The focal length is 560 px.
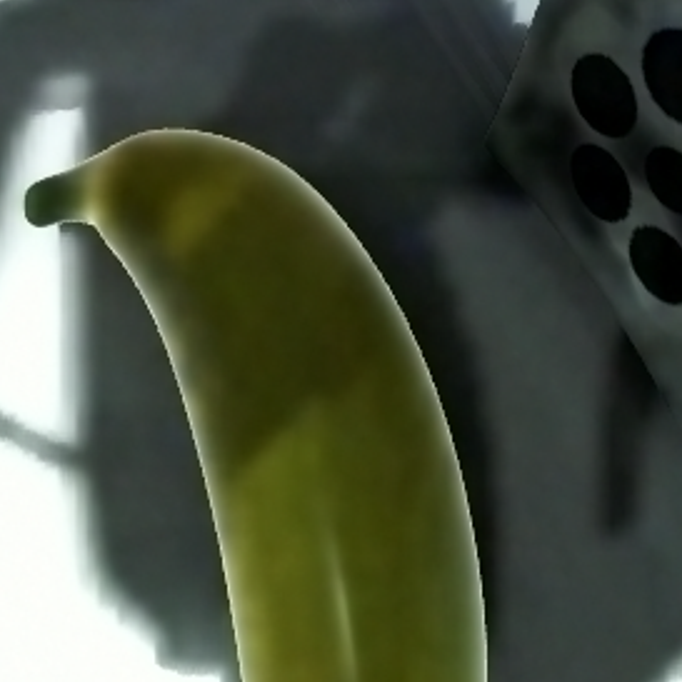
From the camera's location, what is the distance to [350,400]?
0.210 ft

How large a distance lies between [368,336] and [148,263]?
3.7 cm

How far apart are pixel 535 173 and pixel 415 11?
0.073 metres

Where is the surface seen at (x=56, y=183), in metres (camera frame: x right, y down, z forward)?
(-0.059, -0.035, 0.103)

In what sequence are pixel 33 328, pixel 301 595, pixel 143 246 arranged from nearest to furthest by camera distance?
pixel 301 595, pixel 143 246, pixel 33 328

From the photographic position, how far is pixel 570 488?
9.7 centimetres

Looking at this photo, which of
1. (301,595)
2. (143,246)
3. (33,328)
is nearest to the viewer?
(301,595)

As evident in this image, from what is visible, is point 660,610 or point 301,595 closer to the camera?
point 301,595

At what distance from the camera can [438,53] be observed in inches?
5.29

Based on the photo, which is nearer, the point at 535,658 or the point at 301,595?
the point at 301,595

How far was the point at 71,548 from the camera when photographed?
95 millimetres

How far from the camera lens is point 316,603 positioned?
0.056 metres

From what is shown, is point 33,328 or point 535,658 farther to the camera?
point 33,328

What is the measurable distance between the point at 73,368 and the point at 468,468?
8.2cm

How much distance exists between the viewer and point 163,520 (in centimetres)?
9.6

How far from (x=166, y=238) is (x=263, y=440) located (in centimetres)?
3.6

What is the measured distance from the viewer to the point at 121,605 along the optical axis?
0.091m

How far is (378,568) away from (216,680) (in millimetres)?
55

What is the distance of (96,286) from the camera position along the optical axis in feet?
0.371

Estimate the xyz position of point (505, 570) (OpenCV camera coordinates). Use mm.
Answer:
(30, 41, 92)

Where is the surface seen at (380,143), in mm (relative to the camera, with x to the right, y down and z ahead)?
(9, -46, 123)

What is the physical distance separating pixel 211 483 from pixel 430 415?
30 millimetres

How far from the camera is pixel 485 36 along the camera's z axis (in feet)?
0.451
